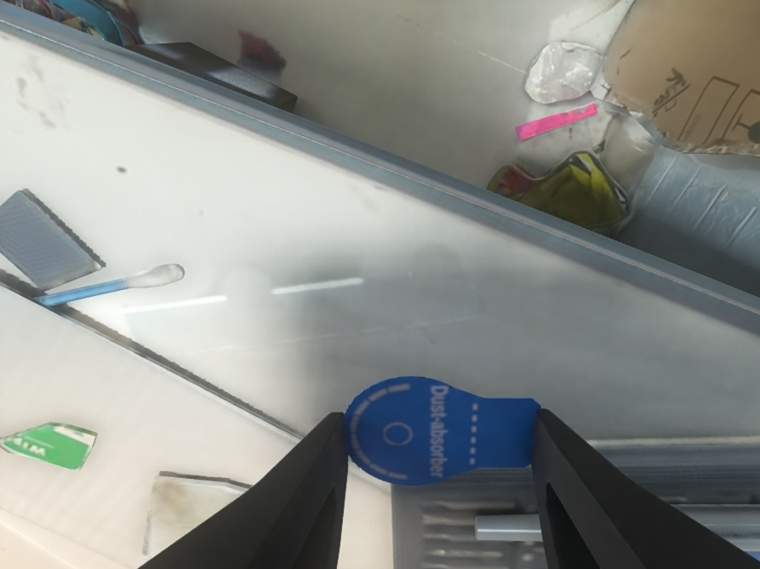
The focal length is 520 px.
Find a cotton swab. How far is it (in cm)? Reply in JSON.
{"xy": [143, 277], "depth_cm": 13.5}
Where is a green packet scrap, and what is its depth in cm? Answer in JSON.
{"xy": [56, 437], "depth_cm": 15.2}
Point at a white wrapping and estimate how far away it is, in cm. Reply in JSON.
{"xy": [561, 62], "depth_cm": 85.6}
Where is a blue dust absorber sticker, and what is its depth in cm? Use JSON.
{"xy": [385, 417], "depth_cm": 10.9}
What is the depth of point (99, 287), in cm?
13.6
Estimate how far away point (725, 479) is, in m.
0.151
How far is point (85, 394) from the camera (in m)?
0.149
